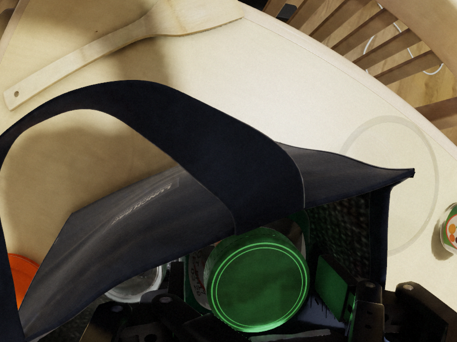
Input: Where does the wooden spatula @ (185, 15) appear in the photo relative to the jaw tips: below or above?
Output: In the photo, the wooden spatula @ (185, 15) is above the jaw tips.
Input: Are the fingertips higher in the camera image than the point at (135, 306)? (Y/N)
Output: Y.
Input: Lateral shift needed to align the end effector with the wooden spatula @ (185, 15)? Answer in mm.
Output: Approximately 39 millimetres to the left.
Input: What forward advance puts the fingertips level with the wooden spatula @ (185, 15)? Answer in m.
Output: Estimated 0.184 metres.
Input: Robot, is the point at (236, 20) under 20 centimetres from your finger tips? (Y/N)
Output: N
